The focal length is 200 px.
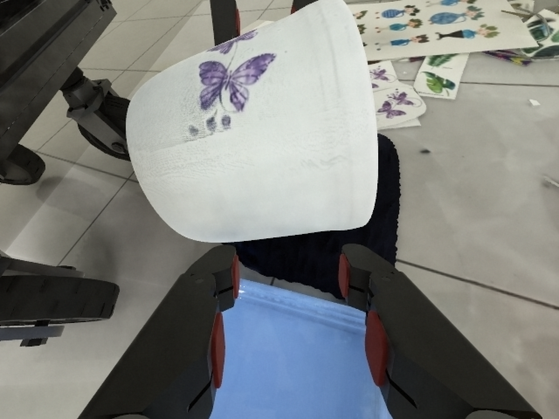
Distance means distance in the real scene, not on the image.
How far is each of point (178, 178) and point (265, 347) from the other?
0.776 ft

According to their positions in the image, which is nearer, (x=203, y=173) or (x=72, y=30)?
(x=203, y=173)

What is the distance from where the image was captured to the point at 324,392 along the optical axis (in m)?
0.23

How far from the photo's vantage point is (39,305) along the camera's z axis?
0.22 metres

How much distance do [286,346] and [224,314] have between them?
3.78 inches

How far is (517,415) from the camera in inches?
2.77

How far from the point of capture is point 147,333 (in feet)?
0.33

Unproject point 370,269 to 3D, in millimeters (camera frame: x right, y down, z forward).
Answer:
(72, 47, 161)

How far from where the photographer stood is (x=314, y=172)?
0.525 feet

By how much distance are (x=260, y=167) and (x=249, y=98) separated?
0.05 meters

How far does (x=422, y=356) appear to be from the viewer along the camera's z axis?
0.09 meters

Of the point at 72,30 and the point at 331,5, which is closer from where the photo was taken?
the point at 331,5

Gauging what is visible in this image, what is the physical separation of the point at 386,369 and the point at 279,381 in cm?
19.7

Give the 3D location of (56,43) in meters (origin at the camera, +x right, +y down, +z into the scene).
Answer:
(-0.257, -0.192, 0.234)

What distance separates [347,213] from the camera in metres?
0.19

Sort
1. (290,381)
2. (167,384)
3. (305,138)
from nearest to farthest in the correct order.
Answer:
(167,384) < (305,138) < (290,381)

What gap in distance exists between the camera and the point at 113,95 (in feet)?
1.26
